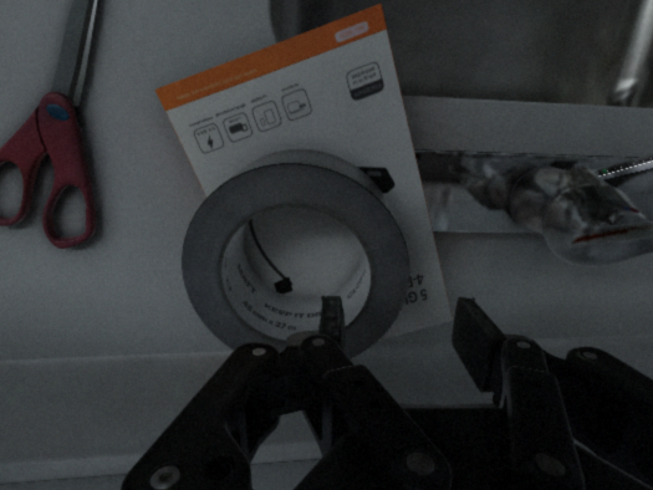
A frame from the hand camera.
(1) Sideways move to line up with the tape roll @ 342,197, please. Give it in cm.
Solution: 2.4 to the left
(2) Sideways move to line up with the red-handled scissors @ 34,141, please. Give it in cm.
Solution: 21.0 to the left
(3) Determine if point 478,268 is positioned left of the end effector. Answer yes or no.
Solution: No
(4) Would you say the end effector should go up or down, in its camera view, to point directly at the red-handled scissors?
Solution: up
(5) Gripper-frame vertical error to the tape roll, in cm?
Solution: 4.9 up
